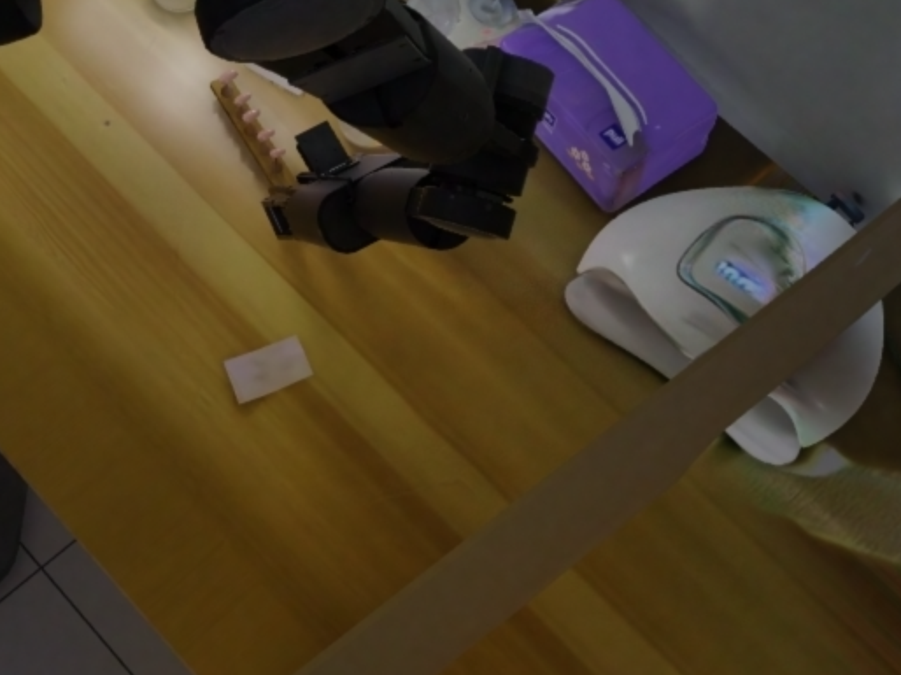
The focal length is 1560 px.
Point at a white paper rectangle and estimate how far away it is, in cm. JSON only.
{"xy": [244, 376], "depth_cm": 117.8}
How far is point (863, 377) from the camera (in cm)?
111.7
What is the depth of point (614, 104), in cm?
119.4
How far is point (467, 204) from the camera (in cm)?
87.6
